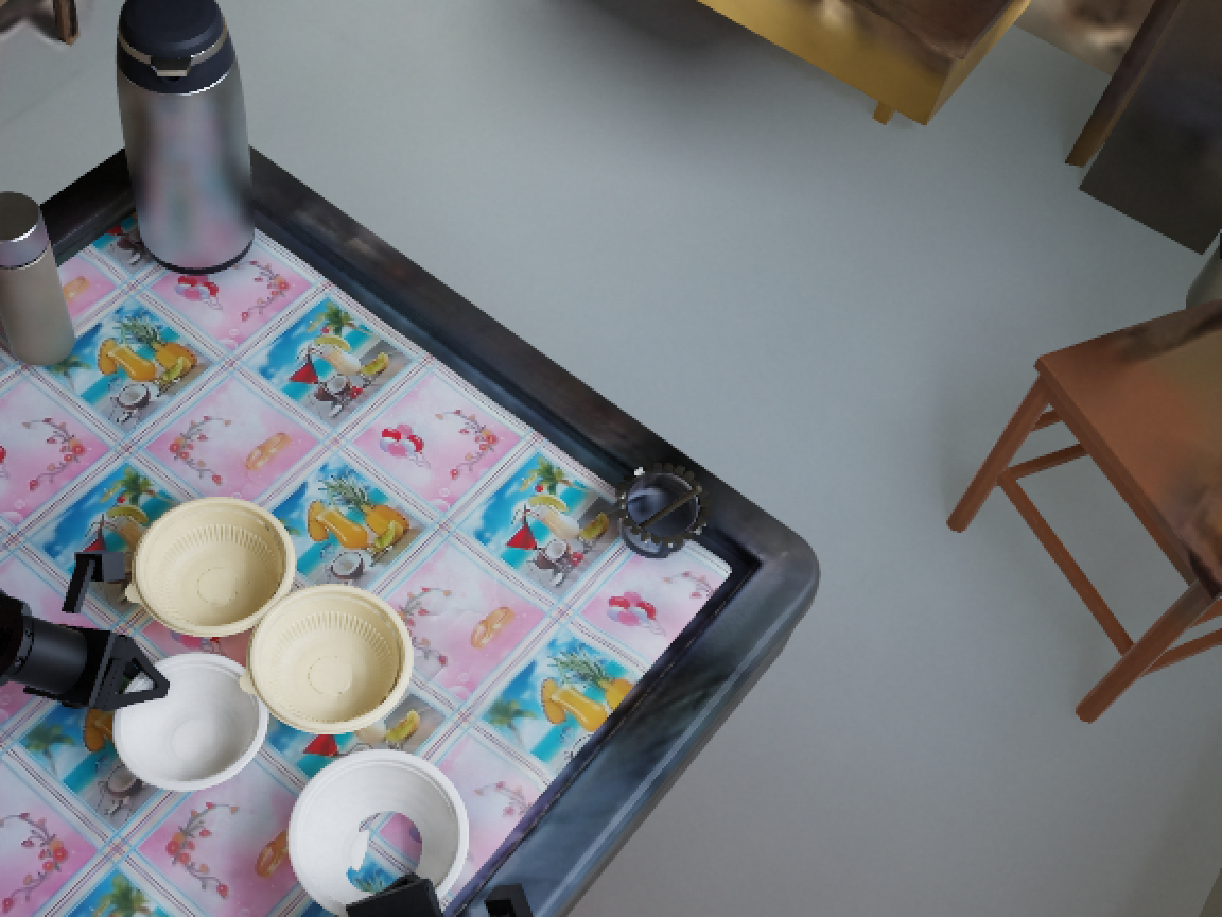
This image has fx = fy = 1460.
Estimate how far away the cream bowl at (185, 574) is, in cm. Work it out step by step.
Physical size ~ 15.2 cm
Edges: (136, 547), (290, 585)
Apparent size = sqrt((290 - 136)**2 + (585 - 547)**2) = 159 px
Distance from the camera = focal length * physical size / apparent size = 1460 * 15.2 / 159 = 139.6 cm
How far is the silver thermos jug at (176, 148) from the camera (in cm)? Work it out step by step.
Physical size ~ 12.5 cm
Edges: (125, 154), (247, 142)
Apparent size = sqrt((247 - 125)**2 + (154 - 142)**2) = 123 px
Distance from the camera = focal length * physical size / apparent size = 1460 * 12.5 / 123 = 148.4 cm
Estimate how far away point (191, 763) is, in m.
1.331
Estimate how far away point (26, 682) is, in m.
1.233
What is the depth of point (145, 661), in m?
1.307
